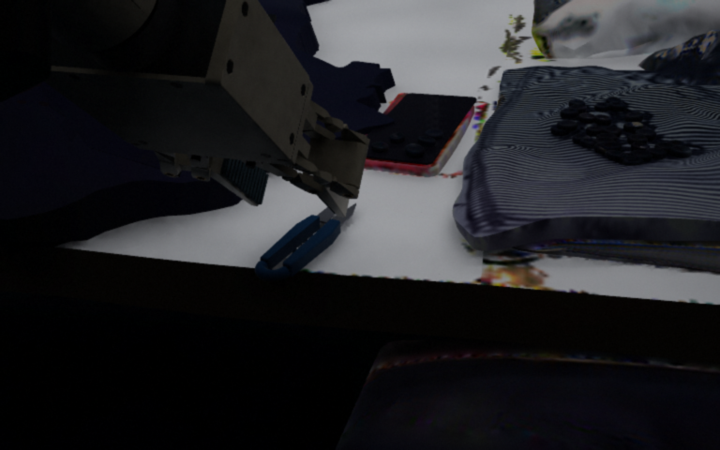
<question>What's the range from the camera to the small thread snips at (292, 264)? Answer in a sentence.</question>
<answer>It's roughly 46.8cm from the lens.</answer>
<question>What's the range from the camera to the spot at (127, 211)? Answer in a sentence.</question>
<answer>It's roughly 53.0cm from the lens.</answer>
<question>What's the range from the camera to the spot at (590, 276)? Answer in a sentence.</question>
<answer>It's roughly 46.1cm from the lens.</answer>
